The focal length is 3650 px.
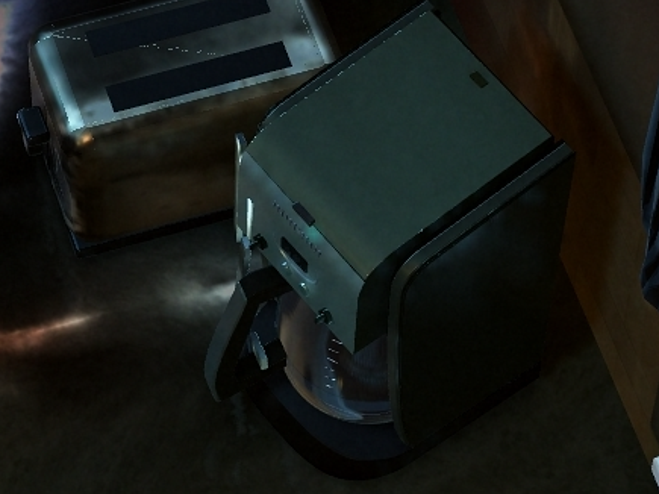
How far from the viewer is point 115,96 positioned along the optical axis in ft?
10.231

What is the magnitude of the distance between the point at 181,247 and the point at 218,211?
0.047m

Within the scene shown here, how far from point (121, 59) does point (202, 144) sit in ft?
0.330

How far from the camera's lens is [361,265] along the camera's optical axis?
2.848 metres

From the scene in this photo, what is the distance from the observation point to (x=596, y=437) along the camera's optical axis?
3.160m

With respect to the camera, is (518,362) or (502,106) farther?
(518,362)

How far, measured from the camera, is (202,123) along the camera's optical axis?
10.232 feet

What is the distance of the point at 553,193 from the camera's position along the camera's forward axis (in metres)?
2.917

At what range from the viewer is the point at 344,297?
2.884 meters

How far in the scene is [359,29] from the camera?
11.089 ft

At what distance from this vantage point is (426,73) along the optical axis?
114.80 inches

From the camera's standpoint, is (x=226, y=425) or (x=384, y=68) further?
(x=226, y=425)

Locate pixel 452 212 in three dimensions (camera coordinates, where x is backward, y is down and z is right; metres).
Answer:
(-2.865, -0.027, 0.096)

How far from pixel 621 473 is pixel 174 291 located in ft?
1.399

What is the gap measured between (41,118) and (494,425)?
47.4 cm

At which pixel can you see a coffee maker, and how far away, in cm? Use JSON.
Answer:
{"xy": [402, 146], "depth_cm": 288.6}

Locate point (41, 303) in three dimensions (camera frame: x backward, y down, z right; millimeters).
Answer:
(-3215, 50, -254)
